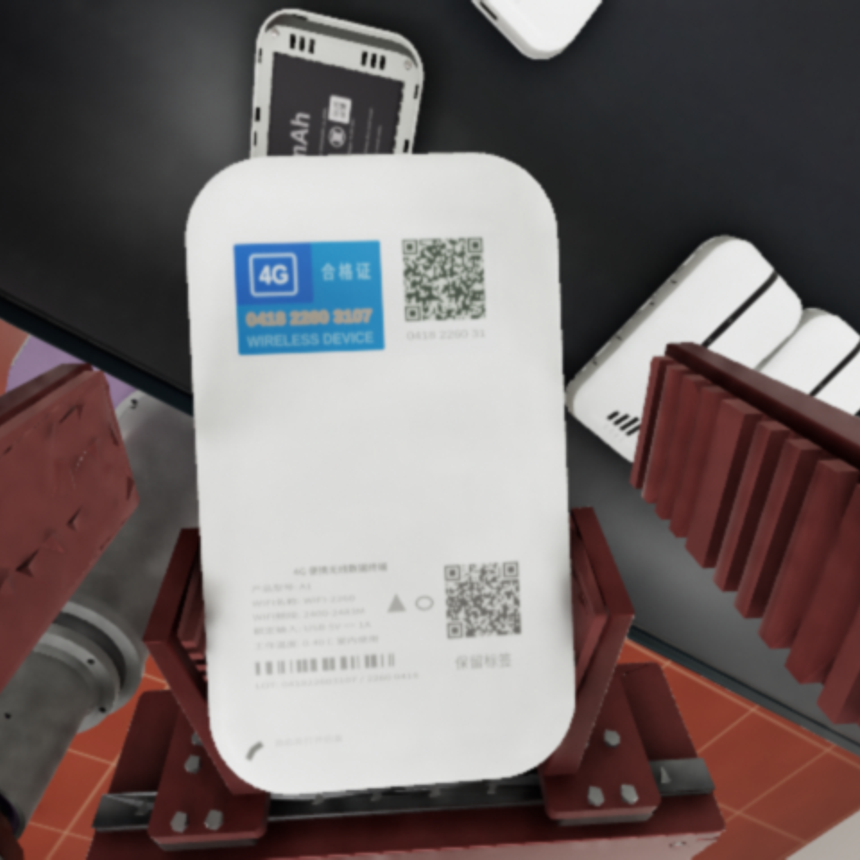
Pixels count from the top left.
Report the distance the open pocket router @ 337,42 lies ahead of the fingertips along the gripper's heading.
(A) 604 mm
(B) 317 mm
(C) 167 mm
C

Up or down relative to the camera picture to get the arm pointing at the open pocket router @ 337,42?
(A) down
(B) up
B

What's the straight-line gap from fingertip to the point at 391,461?
12 mm

how far to strafe and how far to raise or lower to aim at the point at 319,24
(A) 20 mm left, then 84 mm up
(B) 20 mm left, then 84 mm down
A

Please say whether the open pocket router @ 337,42 lies to the right of the robot's hand.
(A) Yes
(B) No
B

